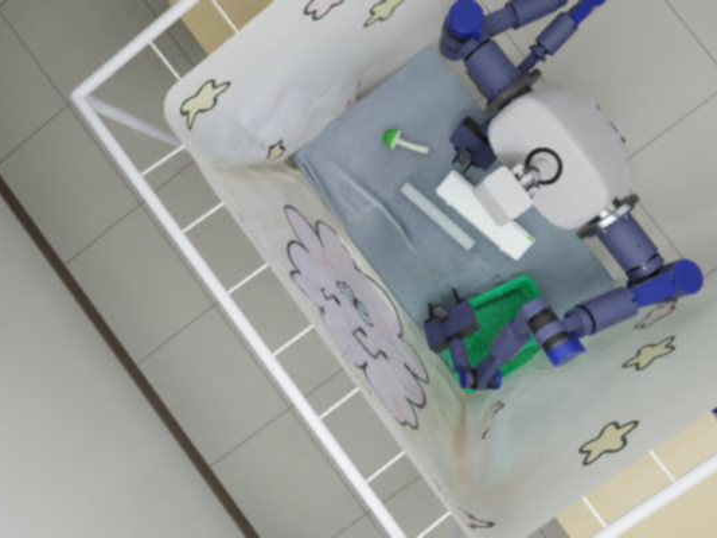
Query: i need the depth for the white wrap dispenser box seen at (462, 190)
Measure in m.
Result: 1.98 m.
Query: In this picture, how far from the camera is point (693, 190), in m?
Result: 2.68 m.
Query: i need the depth for the plastic wrap roll seen at (440, 221)
Measure in m.
Result: 2.03 m.
Query: Quick one: depth of point (675, 2), in m?
Result: 2.67 m.
